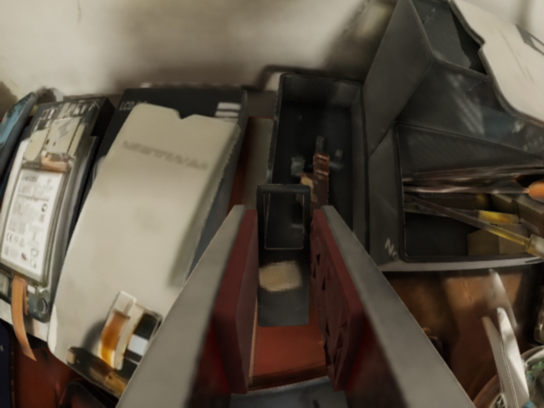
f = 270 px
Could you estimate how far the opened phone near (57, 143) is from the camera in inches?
The opened phone near (57, 143) sits about 4.9 inches away.

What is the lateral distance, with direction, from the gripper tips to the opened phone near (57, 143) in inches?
That's 5.8 inches to the left.

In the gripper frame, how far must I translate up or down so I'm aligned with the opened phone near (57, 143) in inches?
Target offset 1.2 inches up.

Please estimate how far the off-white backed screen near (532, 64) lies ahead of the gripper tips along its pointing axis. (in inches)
That'd be 0.4 inches.

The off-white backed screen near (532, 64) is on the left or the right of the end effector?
Confirmed: right.

